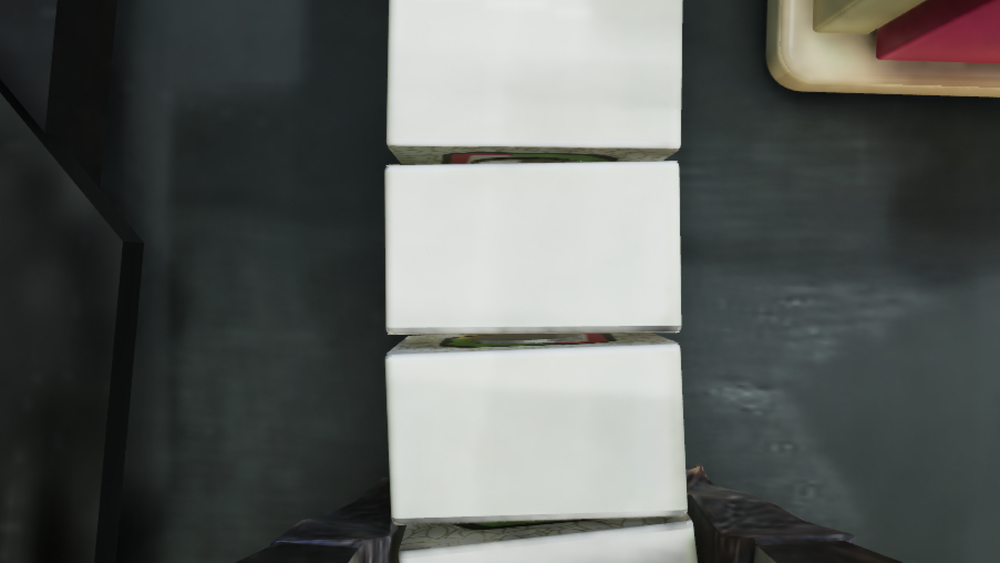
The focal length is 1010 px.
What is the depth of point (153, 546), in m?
0.184
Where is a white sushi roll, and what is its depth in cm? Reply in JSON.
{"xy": [559, 253], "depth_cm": 12.2}
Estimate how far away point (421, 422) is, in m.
0.123
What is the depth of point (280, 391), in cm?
18.4
